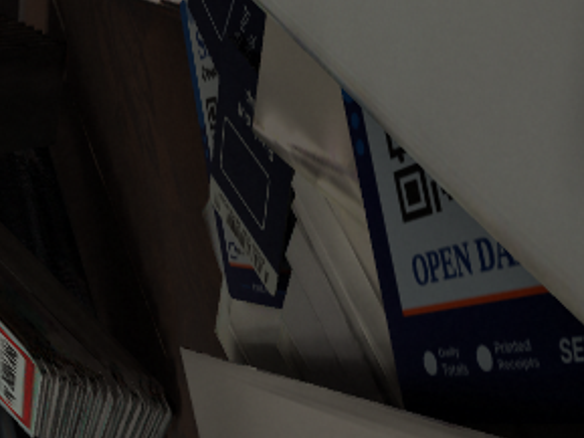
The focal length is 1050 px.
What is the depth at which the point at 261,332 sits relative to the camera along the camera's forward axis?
30.0cm

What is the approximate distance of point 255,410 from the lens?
0.232m

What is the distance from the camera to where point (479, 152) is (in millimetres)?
112

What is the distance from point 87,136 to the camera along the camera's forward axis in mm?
507

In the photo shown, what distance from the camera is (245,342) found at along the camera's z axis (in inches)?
12.36

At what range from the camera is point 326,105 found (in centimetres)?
20.5

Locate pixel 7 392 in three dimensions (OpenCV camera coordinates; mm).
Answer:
(-126, 76, 492)

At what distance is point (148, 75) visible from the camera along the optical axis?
0.380 m

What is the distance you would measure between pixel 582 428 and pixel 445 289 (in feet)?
0.087

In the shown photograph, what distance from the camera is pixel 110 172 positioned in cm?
47.6

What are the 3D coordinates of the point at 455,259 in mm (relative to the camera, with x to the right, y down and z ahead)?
(23, 6, 144)

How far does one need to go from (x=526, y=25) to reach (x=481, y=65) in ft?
0.038

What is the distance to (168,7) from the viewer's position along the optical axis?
339mm

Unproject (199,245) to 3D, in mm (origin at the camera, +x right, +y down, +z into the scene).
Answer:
(-31, 9, 364)
